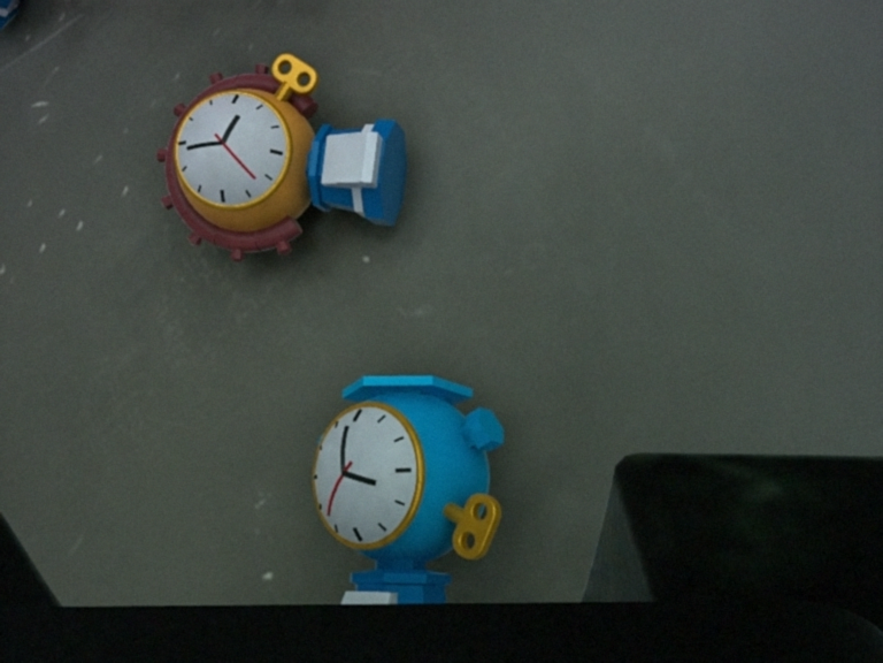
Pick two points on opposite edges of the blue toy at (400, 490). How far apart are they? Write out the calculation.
Physical span ≈ 2.9 cm
Opposite edges: (313, 490), (488, 490)
Apparent span = 488 - 313 = 175 px
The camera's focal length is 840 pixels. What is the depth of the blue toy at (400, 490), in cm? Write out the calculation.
Depth = focal length × physical span / apparent span = 840 × 2.9 / 175 = 13.9 cm
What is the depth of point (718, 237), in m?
0.157
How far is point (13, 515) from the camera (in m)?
0.212
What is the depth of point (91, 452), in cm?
20.4
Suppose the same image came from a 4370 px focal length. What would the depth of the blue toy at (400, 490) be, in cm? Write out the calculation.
Depth = focal length × physical span / apparent span = 4370 × 2.9 / 175 = 72.4 cm
